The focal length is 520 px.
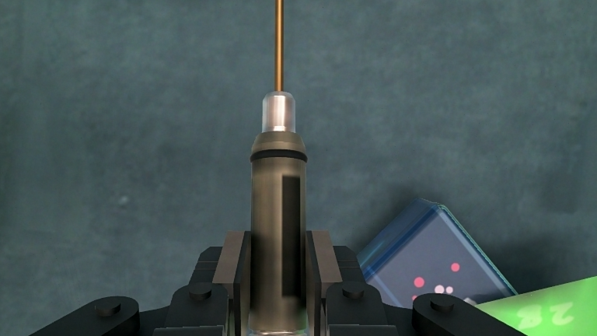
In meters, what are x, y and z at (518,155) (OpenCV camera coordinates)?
(0.113, -0.007, 0.265)

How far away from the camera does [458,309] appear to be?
10.9cm

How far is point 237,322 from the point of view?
12.4 cm

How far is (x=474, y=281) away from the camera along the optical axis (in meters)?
0.227

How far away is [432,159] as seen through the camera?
26.4cm

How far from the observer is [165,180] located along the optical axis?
0.259 meters

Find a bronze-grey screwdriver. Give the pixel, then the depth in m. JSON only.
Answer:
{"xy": [286, 187], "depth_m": 0.155}

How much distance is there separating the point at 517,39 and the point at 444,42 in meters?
0.038

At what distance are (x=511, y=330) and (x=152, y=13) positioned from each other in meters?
0.220

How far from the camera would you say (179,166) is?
0.259 m

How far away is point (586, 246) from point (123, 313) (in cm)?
24.6

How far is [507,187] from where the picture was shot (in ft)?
0.872

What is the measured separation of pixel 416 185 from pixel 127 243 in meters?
0.148

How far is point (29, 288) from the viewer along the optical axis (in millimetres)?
258

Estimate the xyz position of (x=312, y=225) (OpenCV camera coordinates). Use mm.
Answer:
(7, 29, 263)
